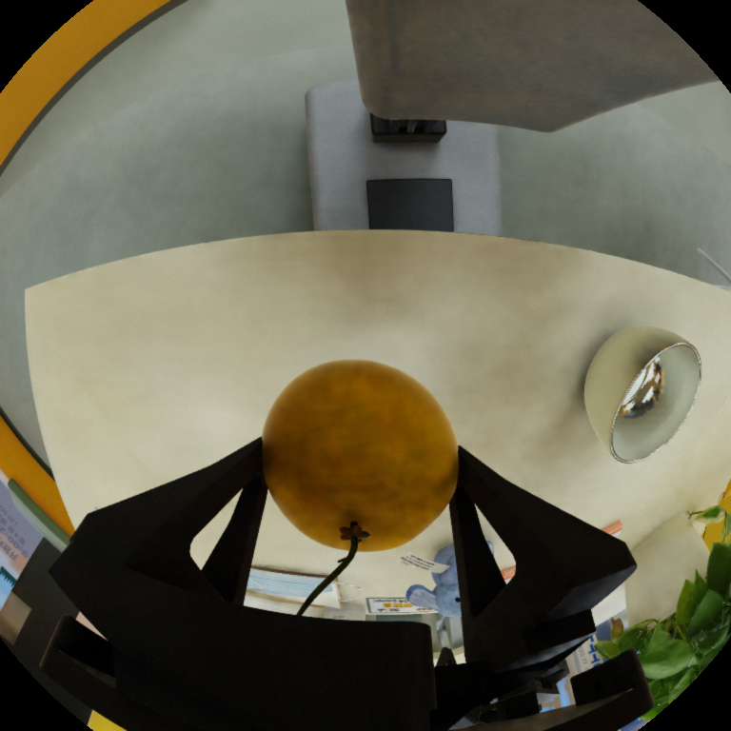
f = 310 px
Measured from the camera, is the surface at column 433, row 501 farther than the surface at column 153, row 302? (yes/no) no
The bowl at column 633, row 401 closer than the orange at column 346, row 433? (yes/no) no
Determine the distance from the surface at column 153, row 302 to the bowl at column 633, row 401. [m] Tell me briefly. Just about 0.434 m.
